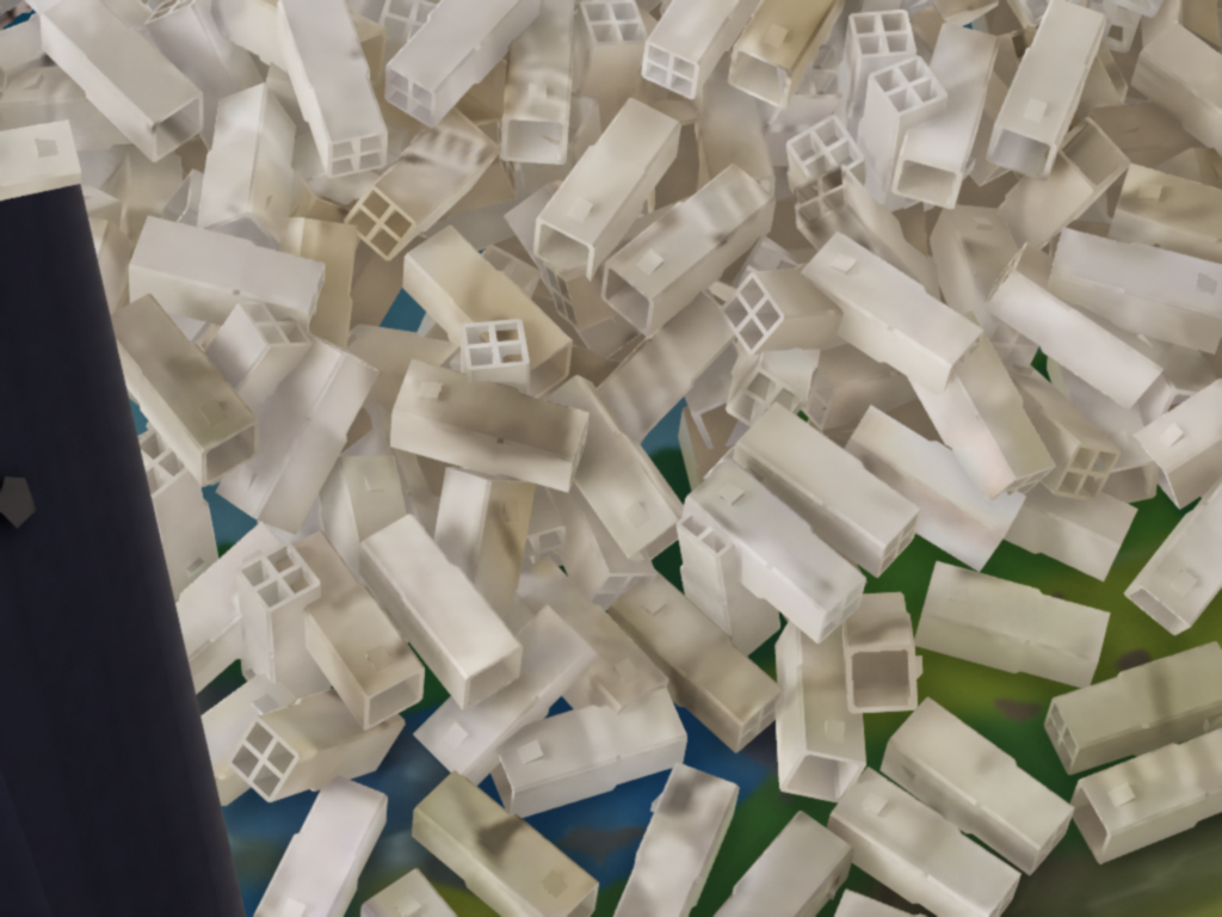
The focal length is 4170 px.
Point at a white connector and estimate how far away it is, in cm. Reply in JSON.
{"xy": [889, 319], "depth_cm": 59.6}
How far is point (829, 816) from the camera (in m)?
0.58
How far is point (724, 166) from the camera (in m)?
0.61
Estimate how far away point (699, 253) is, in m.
0.59
